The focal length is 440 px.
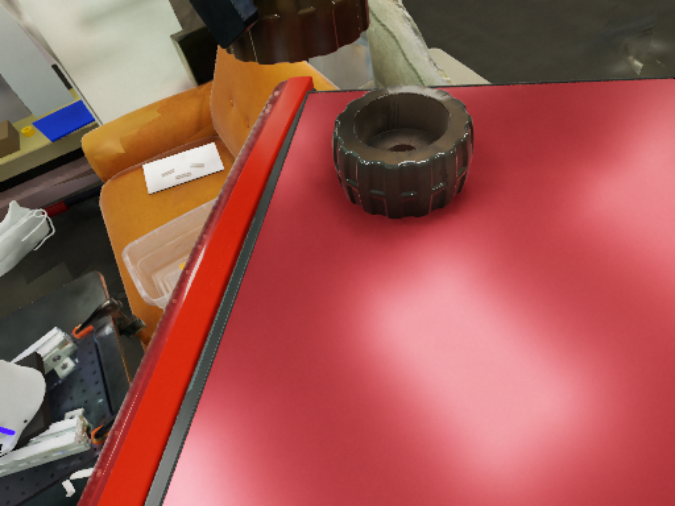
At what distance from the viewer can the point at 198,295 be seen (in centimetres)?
17.5

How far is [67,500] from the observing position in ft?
2.417

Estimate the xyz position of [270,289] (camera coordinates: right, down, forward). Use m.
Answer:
(-0.027, 0.014, 0.175)

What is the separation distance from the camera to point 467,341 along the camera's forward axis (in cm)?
15.0

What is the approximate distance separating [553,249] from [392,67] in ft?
3.760

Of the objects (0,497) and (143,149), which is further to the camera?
(143,149)

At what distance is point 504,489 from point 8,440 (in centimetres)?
89.2

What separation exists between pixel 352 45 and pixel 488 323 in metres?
1.799

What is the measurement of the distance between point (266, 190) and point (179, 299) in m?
0.067

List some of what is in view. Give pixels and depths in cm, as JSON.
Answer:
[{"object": "white board", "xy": [150, 170], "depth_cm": 174.8}, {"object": "dark ribbed cylinder", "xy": [414, 124], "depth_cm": 20.4}]

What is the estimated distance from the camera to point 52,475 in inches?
29.74

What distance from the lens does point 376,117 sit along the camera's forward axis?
0.201 metres

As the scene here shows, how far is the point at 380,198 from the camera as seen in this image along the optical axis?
0.585 feet

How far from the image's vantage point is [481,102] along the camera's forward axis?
0.762 feet

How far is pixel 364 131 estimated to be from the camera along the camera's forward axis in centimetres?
19.9

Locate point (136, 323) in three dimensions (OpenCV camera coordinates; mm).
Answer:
(-466, 164, 1015)

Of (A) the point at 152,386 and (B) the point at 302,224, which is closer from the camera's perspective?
(A) the point at 152,386

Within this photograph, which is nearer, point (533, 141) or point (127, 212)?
point (533, 141)
